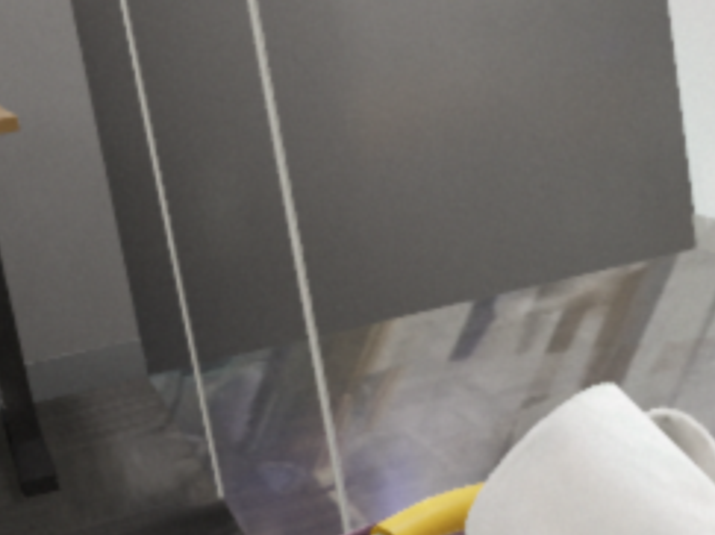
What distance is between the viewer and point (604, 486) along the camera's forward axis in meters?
0.460

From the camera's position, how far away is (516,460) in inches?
18.50

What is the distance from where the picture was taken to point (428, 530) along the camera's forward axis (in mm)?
569

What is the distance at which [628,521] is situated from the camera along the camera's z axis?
45.4cm

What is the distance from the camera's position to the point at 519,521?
46.8cm

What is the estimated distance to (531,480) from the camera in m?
0.467

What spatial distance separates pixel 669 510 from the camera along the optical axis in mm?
455

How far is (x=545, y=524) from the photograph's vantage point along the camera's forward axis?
0.463 meters
